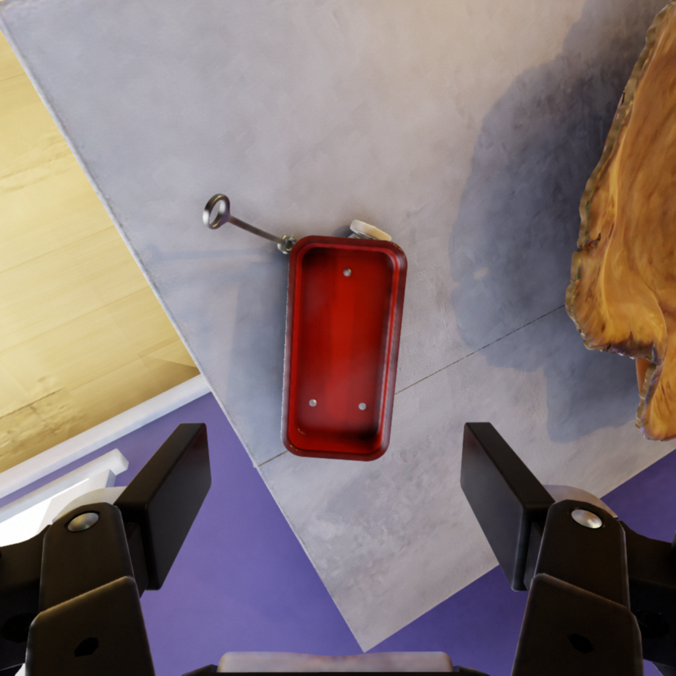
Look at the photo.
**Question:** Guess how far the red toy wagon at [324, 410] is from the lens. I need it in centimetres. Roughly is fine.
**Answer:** ~19 cm

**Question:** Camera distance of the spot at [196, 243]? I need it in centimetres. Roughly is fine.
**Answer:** ~18 cm

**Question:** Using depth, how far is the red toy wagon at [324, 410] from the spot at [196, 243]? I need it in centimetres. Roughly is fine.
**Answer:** ~10 cm

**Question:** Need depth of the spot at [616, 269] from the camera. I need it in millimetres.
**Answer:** ~246 mm

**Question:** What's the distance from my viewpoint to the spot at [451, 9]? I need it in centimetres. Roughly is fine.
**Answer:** ~18 cm

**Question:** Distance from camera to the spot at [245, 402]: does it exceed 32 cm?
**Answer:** No

